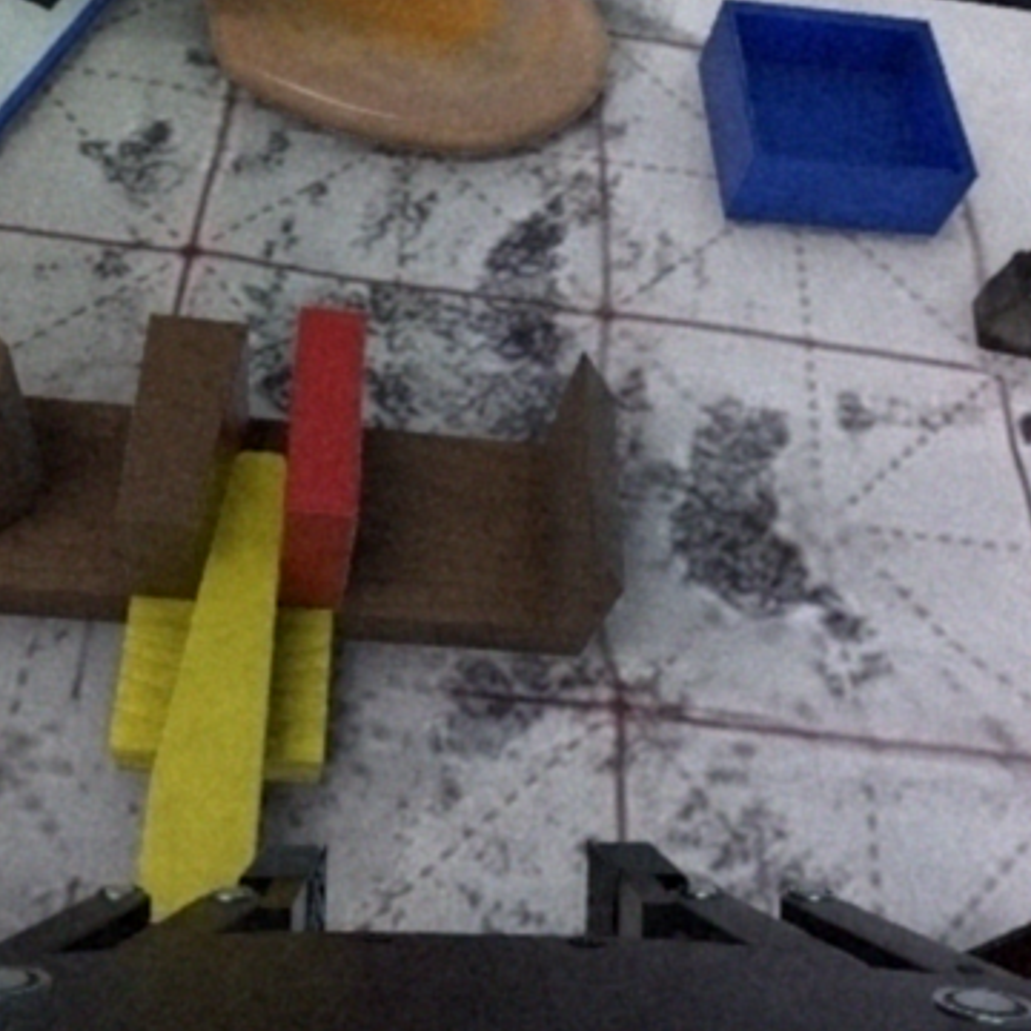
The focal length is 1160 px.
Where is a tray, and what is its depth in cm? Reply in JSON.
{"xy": [834, 141], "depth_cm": 30.8}
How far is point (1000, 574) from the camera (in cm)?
26.2
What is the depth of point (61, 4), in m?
0.296
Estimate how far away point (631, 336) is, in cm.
27.8
